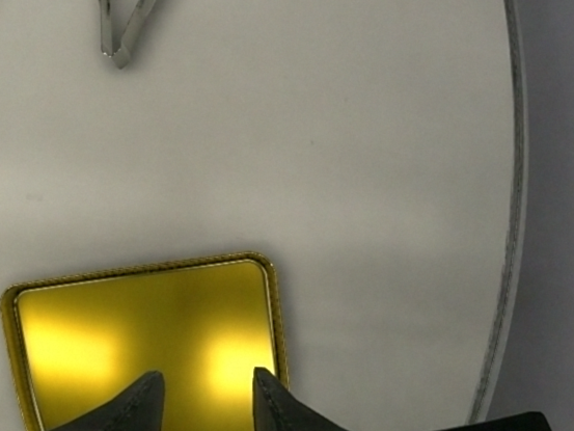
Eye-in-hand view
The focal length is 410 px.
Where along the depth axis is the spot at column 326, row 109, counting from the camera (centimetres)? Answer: About 25.9 cm.
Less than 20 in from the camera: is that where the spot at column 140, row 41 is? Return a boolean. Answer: True
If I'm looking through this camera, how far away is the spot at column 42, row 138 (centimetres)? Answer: About 22.7 cm.
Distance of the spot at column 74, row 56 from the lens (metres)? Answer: About 0.233 m.
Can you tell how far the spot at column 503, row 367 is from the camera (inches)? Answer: About 12.8 in.
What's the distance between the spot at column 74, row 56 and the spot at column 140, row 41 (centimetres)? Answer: About 4.6 cm.
